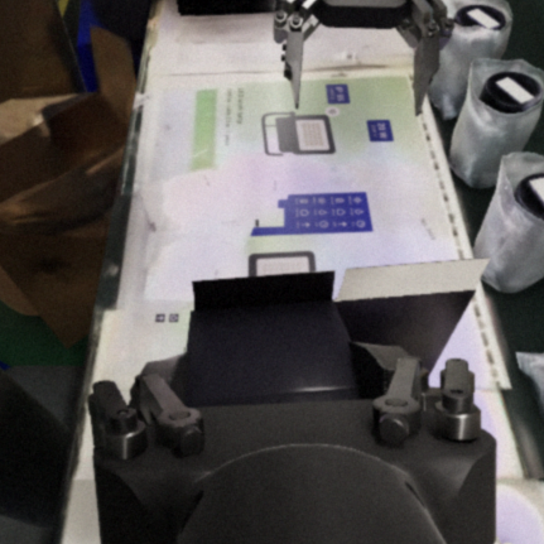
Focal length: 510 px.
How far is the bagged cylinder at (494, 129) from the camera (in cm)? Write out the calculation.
Real size ≈ 15.1 cm
Edge pixels: (480, 187), (513, 59)
Apparent size = sqrt((513 - 480)^2 + (187 - 59)^2) = 132 px
Depth = focal length * real size / apparent size = 510 * 15.1 / 132 = 58.3 cm
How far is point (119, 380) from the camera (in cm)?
52.2
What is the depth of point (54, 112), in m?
1.122
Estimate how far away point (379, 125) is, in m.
0.702
